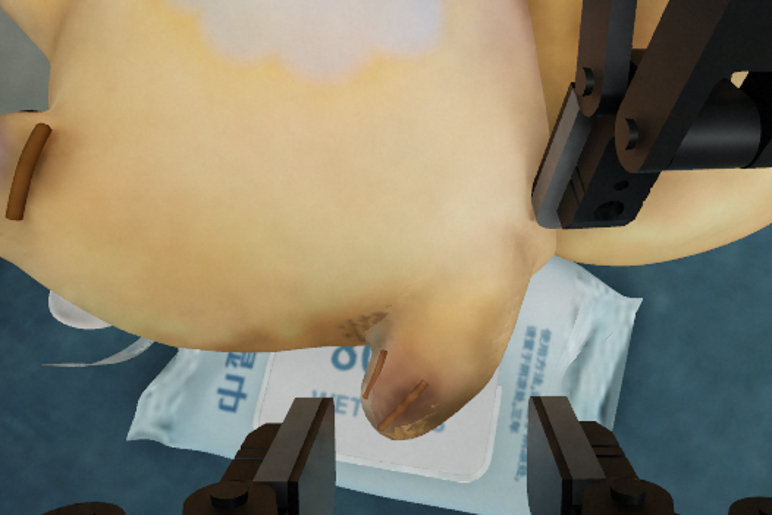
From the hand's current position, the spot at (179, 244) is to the left.
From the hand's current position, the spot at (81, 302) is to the left.
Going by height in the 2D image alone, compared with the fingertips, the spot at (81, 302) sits higher.
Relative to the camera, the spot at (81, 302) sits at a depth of 16.9 cm.
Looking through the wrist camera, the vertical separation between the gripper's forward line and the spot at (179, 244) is 3.7 cm up.
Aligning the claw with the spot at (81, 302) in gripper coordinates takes 7.2 cm left and 2.4 cm up.
